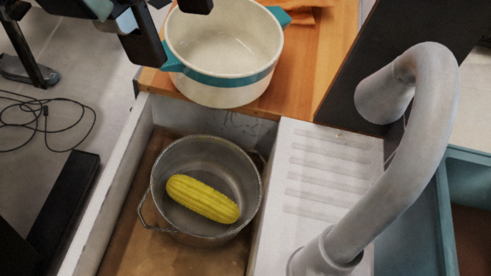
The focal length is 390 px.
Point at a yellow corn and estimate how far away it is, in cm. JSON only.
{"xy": [201, 196], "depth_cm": 44.1}
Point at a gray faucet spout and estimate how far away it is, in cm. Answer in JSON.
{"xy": [374, 96], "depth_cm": 26.6}
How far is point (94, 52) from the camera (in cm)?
120.7
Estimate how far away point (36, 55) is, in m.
1.17
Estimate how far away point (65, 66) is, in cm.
116.4
